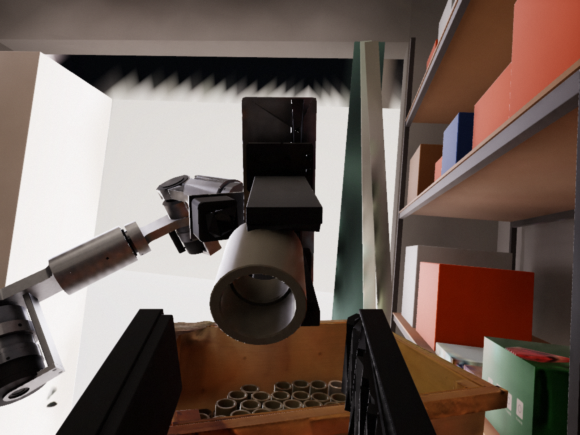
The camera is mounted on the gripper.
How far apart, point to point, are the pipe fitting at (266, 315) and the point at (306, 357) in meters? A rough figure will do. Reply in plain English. approx 0.60 m
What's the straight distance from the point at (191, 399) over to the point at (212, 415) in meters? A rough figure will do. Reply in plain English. About 0.04 m apart.
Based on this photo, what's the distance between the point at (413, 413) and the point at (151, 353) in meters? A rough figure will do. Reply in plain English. My estimate is 0.06 m.
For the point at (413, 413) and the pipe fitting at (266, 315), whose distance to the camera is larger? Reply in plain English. Probably the pipe fitting at (266, 315).
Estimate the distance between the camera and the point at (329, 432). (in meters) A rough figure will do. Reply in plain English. Depth: 0.40 m.
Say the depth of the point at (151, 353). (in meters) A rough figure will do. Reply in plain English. Maybe 0.09 m.
